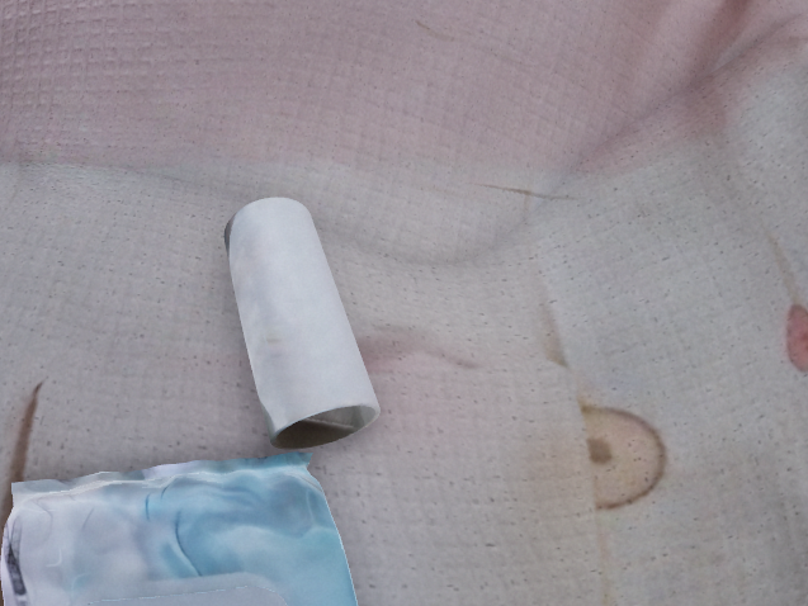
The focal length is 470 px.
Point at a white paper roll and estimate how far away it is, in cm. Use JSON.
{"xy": [289, 380], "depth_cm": 15.7}
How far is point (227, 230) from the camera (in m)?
0.199
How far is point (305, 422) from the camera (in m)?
0.188
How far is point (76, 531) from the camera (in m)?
0.103
